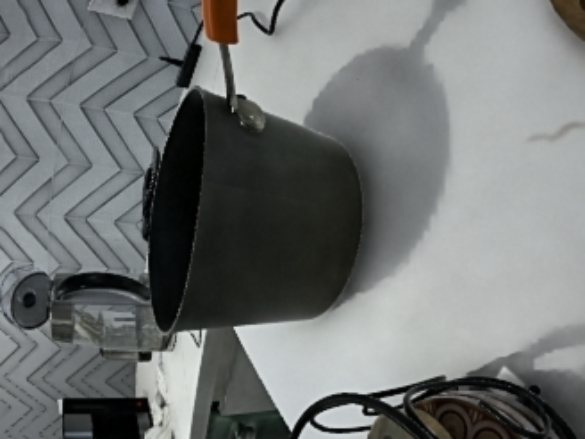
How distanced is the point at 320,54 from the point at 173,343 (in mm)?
564

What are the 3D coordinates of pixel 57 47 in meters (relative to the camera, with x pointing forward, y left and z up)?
(0.802, 0.590, 0.432)

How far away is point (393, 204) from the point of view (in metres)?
0.230

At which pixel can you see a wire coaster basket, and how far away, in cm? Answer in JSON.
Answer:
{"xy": [307, 416], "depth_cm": 13.6}

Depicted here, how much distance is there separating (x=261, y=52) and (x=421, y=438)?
19.30 inches

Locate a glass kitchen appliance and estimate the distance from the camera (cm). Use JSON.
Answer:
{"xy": [88, 300], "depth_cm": 60.7}

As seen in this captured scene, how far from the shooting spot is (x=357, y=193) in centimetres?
25.1

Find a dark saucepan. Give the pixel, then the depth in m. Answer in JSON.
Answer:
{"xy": [295, 247], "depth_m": 0.223}

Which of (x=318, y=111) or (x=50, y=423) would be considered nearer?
(x=318, y=111)

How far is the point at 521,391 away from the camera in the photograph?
12.8cm

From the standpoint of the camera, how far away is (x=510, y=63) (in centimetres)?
16.6

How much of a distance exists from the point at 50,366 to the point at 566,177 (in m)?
1.431

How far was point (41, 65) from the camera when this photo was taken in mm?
801

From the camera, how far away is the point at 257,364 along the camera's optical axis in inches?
14.46

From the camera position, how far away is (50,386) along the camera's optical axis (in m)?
1.117

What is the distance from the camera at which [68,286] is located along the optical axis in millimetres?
557

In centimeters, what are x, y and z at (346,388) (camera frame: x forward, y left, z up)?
(24.3, -3.4, -11.2)

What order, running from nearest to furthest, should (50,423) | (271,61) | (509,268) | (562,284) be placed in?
(562,284) < (509,268) < (271,61) < (50,423)

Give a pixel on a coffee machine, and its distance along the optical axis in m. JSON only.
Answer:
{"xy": [79, 422], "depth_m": 0.817}

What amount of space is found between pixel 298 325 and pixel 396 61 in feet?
0.696

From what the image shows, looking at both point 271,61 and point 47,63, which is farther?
point 47,63
